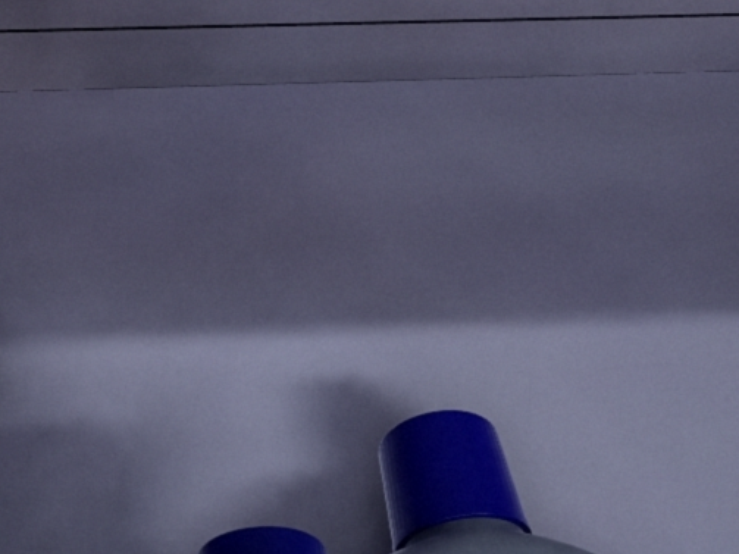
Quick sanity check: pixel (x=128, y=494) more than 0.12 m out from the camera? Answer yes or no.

Yes.

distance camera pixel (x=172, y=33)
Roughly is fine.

0.40 m.

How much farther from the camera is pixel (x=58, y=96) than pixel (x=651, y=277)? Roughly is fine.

0.06 m.

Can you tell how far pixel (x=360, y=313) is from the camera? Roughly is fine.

0.32 m.

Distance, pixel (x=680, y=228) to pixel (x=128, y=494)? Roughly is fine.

0.27 m.

